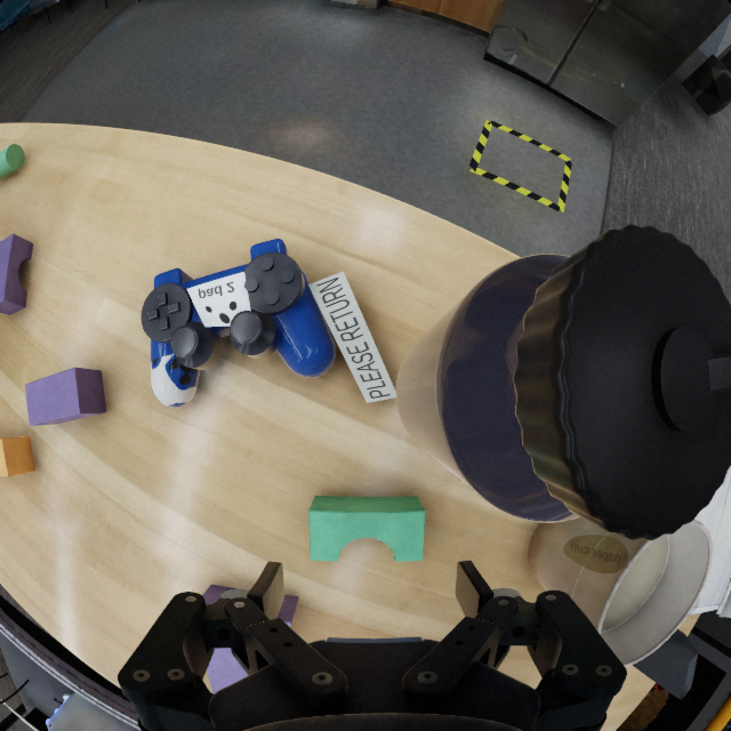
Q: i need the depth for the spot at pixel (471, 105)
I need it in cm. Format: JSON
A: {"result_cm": 137.1}
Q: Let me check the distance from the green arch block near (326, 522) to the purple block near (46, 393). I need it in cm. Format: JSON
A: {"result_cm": 25.0}
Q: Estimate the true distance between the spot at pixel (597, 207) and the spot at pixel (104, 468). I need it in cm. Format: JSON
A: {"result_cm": 195.7}
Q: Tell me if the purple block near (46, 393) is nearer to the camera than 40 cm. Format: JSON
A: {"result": true}
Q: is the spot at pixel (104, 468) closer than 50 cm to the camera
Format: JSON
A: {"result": true}
